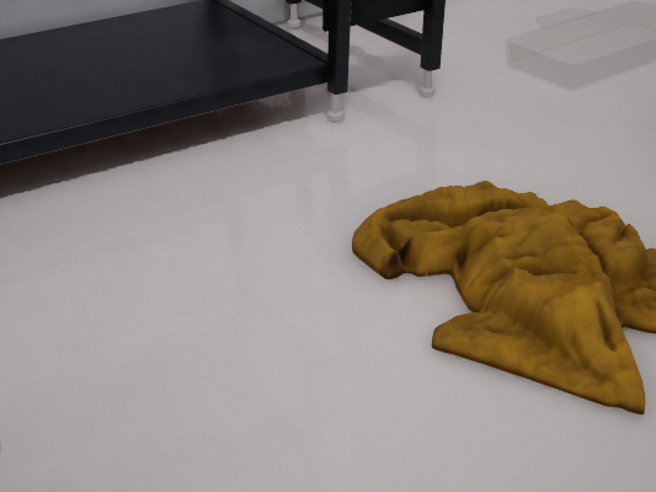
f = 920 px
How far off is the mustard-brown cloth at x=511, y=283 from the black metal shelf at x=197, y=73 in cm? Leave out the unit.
25.3
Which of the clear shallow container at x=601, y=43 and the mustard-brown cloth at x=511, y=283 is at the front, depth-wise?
mustard-brown cloth
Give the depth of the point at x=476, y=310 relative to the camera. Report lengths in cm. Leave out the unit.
39.8
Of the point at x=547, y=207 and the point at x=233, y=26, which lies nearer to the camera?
point at x=547, y=207
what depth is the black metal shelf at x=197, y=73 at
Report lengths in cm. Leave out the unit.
54.6
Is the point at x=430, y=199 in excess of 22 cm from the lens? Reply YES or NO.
YES
